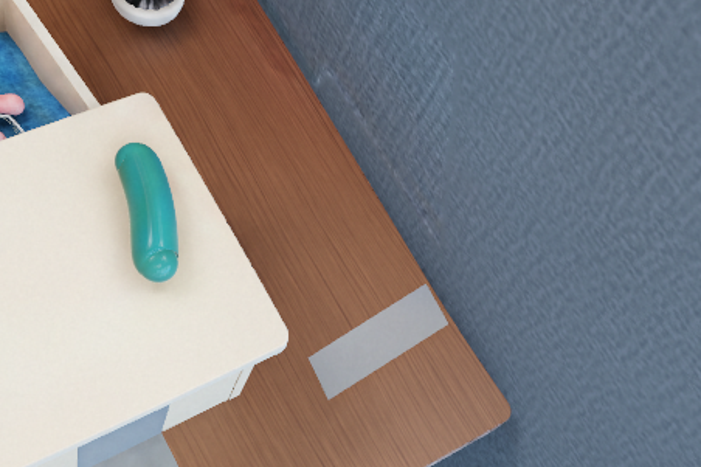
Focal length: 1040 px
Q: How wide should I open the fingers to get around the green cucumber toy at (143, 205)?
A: 21 mm.
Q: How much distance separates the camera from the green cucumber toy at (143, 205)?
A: 473 mm.
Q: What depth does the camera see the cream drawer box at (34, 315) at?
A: 465 mm.
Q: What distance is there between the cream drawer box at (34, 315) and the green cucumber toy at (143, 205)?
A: 69 mm.
